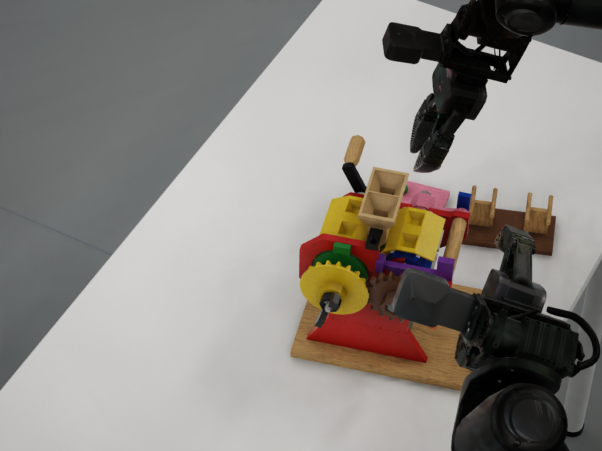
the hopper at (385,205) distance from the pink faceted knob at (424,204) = 0.3 ft
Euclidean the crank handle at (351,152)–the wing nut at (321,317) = 0.8 ft
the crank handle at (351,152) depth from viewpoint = 7.7 ft
